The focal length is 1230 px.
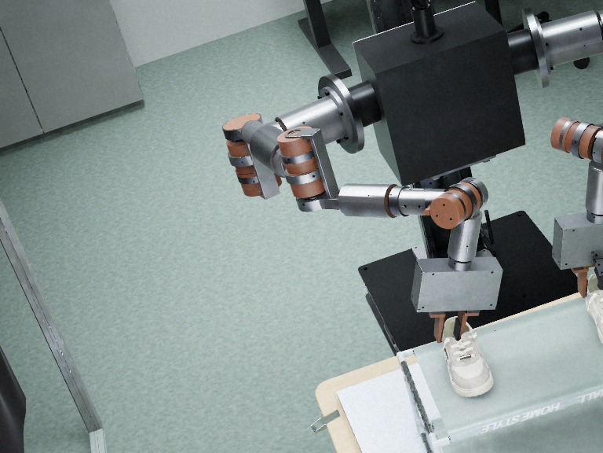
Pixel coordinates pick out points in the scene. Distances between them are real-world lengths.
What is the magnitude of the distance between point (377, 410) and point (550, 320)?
41.2 centimetres

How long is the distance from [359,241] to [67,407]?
42.28 inches

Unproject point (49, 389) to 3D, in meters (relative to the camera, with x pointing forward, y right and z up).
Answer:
(3.784, -0.775, -0.501)

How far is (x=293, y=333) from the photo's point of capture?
371.4cm

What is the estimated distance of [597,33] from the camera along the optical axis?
2568 millimetres

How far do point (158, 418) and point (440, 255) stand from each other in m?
1.004

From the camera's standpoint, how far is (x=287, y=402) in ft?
11.337

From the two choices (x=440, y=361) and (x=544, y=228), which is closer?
(x=440, y=361)

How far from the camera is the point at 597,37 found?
2.570 metres

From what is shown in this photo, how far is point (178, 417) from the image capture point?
11.550ft

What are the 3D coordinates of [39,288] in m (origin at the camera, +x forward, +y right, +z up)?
(3.250, -0.691, -0.163)

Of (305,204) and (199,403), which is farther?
(199,403)

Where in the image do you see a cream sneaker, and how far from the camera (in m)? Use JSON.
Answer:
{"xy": [466, 370], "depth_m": 2.148}

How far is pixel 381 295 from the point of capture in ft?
10.170

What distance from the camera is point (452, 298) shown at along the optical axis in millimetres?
2136

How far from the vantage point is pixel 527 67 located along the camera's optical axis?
260.8cm

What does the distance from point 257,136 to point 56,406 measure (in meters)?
1.665
